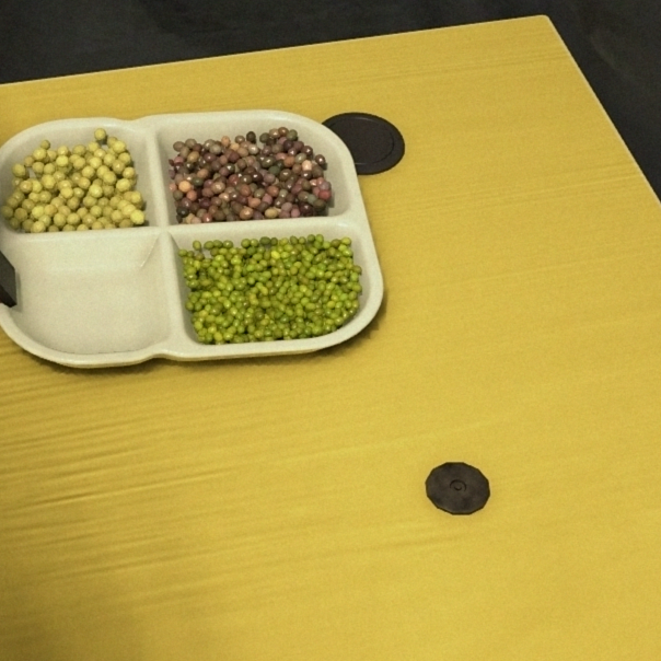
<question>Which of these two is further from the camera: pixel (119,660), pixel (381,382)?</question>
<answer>pixel (381,382)</answer>
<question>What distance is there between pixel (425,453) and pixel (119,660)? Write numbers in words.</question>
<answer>one hundred sixty-one millimetres</answer>
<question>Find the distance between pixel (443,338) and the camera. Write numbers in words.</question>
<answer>eight hundred millimetres</answer>
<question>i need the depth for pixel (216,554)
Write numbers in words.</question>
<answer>seven hundred eleven millimetres</answer>
